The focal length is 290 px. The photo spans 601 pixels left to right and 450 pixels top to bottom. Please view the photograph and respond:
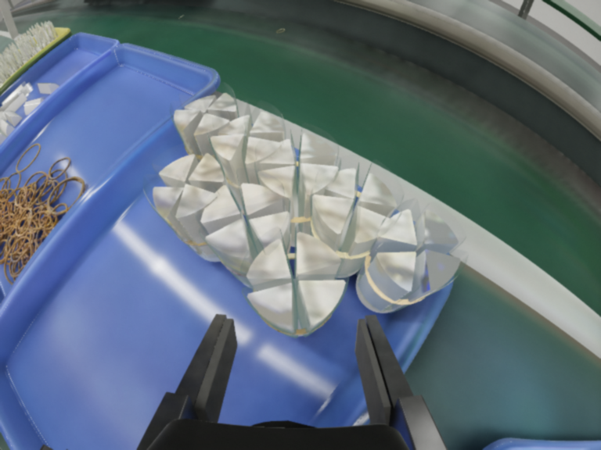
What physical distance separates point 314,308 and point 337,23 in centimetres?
63.3

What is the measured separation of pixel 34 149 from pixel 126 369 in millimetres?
320

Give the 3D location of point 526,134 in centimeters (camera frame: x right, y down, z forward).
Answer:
(42.4, -17.0, 40.8)

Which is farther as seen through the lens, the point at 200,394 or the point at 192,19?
the point at 192,19

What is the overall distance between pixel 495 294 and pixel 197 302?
0.218 meters

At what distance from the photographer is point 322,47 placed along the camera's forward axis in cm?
50.2

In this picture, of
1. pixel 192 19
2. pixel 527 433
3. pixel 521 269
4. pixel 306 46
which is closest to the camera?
pixel 527 433

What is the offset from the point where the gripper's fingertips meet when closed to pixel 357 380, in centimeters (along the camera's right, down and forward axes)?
(3.5, 5.0, 4.6)

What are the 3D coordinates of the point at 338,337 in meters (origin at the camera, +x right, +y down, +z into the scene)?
(0.024, 0.070, 0.170)

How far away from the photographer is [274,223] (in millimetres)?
133

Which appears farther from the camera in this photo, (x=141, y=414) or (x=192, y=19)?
(x=192, y=19)

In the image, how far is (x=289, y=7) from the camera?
0.552m

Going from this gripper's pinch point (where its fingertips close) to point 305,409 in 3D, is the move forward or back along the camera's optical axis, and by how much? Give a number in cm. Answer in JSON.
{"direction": "forward", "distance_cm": 4.6}

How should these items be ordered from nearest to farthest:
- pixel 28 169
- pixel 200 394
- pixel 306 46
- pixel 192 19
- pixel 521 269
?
pixel 200 394, pixel 521 269, pixel 28 169, pixel 306 46, pixel 192 19

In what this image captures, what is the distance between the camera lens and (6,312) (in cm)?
14.0

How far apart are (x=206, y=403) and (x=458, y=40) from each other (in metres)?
0.631

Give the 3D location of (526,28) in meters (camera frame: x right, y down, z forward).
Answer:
(0.614, -0.535, 0.482)

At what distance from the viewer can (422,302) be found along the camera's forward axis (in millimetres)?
159

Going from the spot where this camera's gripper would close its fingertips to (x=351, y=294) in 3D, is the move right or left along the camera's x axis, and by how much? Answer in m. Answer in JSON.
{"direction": "right", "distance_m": 0.035}

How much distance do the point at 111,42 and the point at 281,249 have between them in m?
0.453

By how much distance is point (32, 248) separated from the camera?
0.183 meters

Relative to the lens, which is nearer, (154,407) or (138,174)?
(154,407)

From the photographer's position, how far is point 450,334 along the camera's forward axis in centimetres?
17.1

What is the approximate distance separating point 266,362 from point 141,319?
92 millimetres

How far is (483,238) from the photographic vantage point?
0.667 feet

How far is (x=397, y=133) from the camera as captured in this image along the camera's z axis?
0.389 metres

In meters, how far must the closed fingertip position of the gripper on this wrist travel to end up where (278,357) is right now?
0.074
